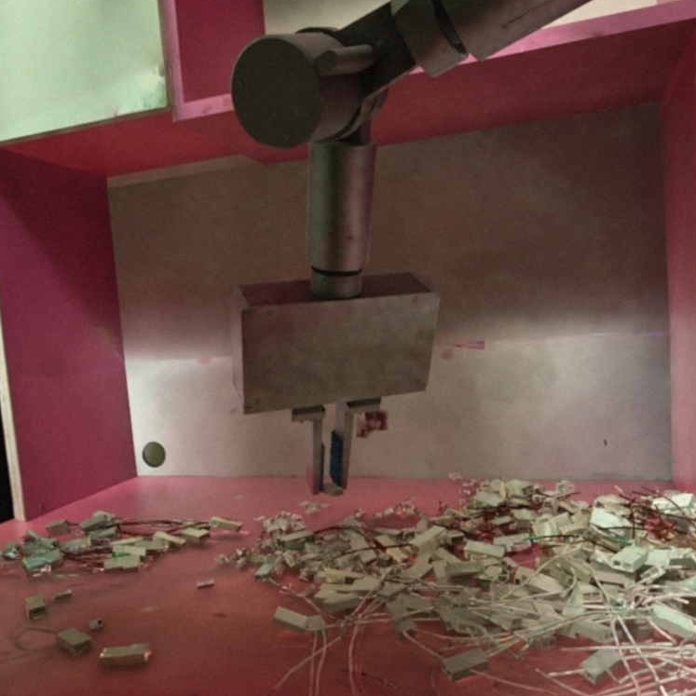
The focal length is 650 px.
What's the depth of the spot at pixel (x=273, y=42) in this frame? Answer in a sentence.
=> Its depth is about 32.1 cm.
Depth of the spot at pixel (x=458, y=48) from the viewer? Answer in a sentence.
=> It's 35.2 cm away.
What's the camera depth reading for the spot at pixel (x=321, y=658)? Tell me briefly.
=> 33.3 cm or so.
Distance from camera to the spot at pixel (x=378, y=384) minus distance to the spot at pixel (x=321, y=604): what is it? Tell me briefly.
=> 8.7 cm more distance.
